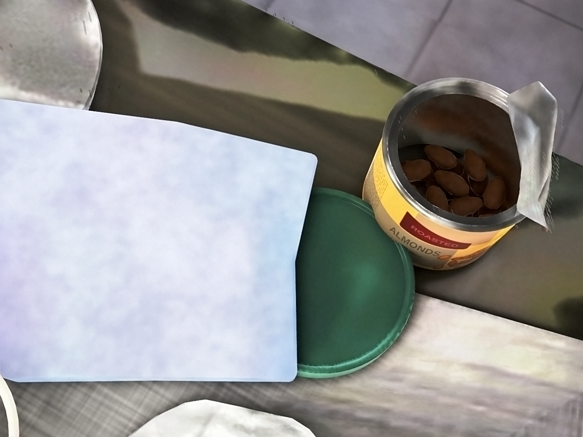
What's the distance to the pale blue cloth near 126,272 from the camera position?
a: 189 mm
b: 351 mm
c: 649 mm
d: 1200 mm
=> b
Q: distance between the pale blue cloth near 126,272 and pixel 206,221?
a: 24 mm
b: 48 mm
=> b
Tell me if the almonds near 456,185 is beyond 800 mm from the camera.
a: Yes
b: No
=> b
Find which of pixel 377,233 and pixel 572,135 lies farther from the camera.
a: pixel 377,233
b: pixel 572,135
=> b
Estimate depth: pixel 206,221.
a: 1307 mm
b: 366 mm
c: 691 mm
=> b
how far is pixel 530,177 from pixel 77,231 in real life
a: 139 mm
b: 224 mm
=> b
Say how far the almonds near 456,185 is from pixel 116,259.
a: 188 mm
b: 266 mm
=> a
